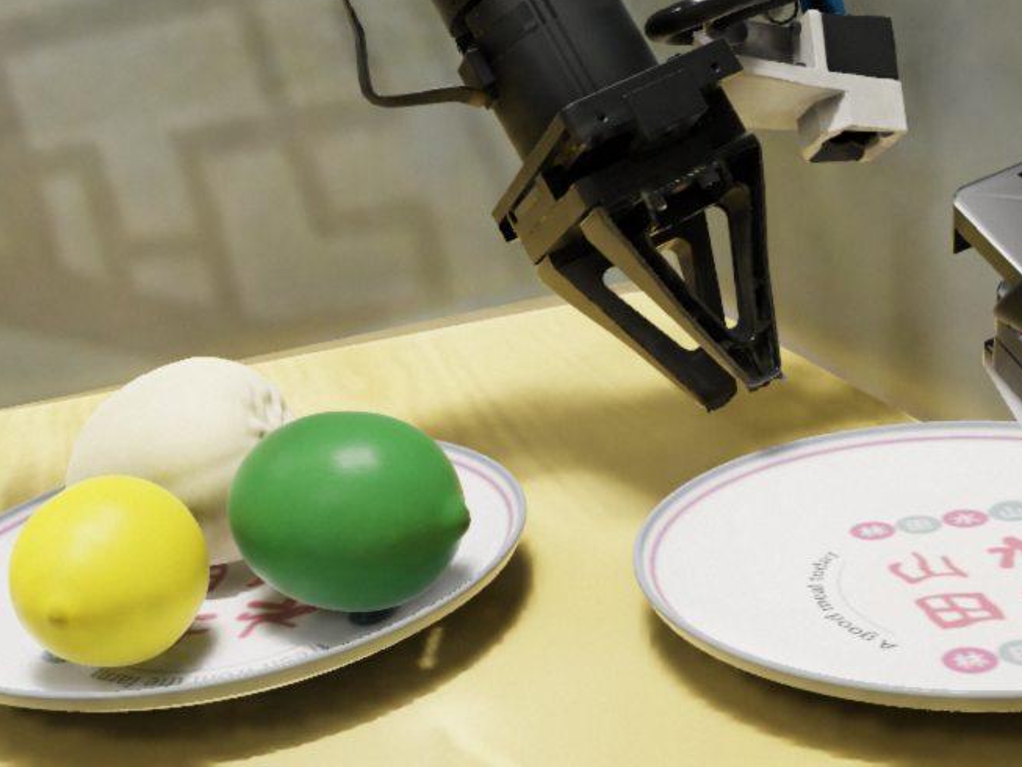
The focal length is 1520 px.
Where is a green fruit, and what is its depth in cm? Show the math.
Position in the image: (329, 511)
Endpoints: (238, 548), (458, 475)
Span in the image = √((458 − 238)² + (548 − 475)²) = 232 px
Actual span ≈ 6.8 cm
Distance from the camera = focal length × actual span / span in the image = 1520 × 6.8 / 232 = 44.6 cm
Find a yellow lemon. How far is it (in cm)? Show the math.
Position in the image: (104, 534)
Endpoints: (7, 571), (209, 571)
Span in the image = 209 − 7 = 202 px
Actual span ≈ 5.6 cm
Distance from the camera = focal length × actual span / span in the image = 1520 × 5.6 / 202 = 42.1 cm
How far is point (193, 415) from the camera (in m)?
0.472
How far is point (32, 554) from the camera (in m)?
0.417
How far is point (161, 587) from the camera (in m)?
0.419
